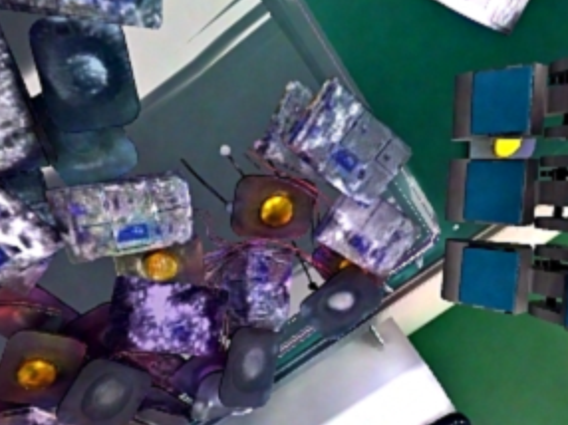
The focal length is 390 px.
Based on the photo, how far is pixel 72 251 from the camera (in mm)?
195

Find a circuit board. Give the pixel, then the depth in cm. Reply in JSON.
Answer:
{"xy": [348, 141], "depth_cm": 20.6}

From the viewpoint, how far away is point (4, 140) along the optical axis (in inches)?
6.53

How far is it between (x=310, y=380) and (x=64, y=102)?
22.9 cm

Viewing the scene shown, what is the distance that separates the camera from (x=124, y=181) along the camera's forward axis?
18.9 cm

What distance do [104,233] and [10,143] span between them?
0.06 meters

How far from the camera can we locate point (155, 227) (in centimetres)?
20.4

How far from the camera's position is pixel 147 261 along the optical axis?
0.692ft

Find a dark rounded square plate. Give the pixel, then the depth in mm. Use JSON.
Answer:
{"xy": [80, 78], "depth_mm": 166}

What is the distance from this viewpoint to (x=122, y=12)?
0.17 meters

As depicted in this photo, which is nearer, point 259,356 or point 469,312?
point 259,356

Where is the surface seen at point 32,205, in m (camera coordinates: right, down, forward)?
(-0.127, -0.003, 0.193)

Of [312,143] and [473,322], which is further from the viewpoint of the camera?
[473,322]

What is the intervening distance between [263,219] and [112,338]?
10.8 centimetres

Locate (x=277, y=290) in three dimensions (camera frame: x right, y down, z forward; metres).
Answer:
(-0.005, 0.051, 0.244)

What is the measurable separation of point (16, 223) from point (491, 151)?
27.1 cm

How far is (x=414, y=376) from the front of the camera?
241mm

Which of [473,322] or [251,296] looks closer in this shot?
[251,296]

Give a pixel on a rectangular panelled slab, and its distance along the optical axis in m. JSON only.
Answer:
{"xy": [134, 221], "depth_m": 0.197}

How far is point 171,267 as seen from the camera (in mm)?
215
